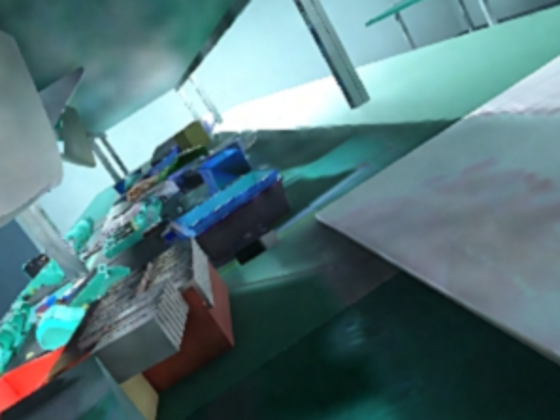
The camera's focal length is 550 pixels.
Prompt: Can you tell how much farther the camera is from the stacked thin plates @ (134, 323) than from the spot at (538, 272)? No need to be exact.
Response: roughly 8 cm

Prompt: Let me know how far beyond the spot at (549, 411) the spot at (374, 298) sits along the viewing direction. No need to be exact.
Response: roughly 19 cm

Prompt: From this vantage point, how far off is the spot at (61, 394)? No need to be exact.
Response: roughly 37 cm

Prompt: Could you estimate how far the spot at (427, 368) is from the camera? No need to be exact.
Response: roughly 34 cm

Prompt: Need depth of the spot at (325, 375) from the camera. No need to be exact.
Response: roughly 39 cm

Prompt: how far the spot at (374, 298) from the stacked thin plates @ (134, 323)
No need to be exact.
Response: roughly 20 cm

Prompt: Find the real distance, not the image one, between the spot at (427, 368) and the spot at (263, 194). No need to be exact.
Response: roughly 50 cm

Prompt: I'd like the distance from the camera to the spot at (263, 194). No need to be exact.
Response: roughly 81 cm

